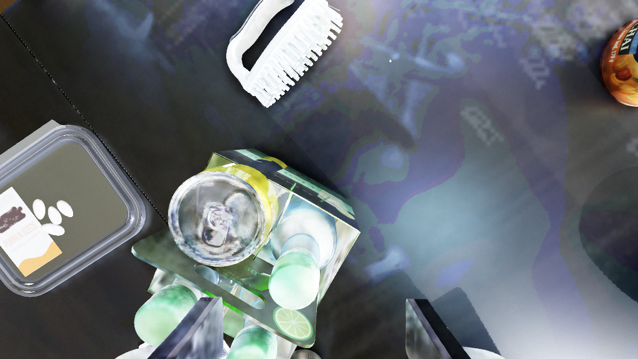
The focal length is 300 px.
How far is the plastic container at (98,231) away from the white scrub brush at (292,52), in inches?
roughly 10.7 inches
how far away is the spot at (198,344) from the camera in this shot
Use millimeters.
roughly 91 millimeters
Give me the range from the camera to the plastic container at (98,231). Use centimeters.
roughly 32.0 centimeters
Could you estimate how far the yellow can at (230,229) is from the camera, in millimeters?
roughly 170 millimeters
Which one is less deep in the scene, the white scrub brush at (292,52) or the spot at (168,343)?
the spot at (168,343)
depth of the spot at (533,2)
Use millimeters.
roughly 285 millimeters
